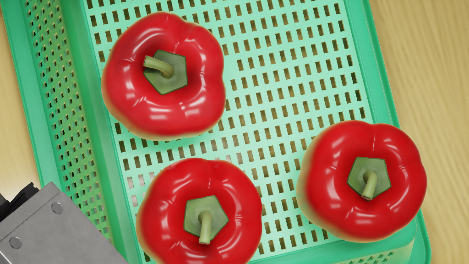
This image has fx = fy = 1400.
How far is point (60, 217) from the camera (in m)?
0.587
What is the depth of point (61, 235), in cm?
58.4
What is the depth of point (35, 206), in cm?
58.4
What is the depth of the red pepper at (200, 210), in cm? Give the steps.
Real size ~ 7.2 cm
Edges: (137, 210), (261, 210)
Size in the image = 261 - 137 = 124 px
Distance = focal length * real size / size in the image = 1400 * 7.2 / 124 = 81.3 cm
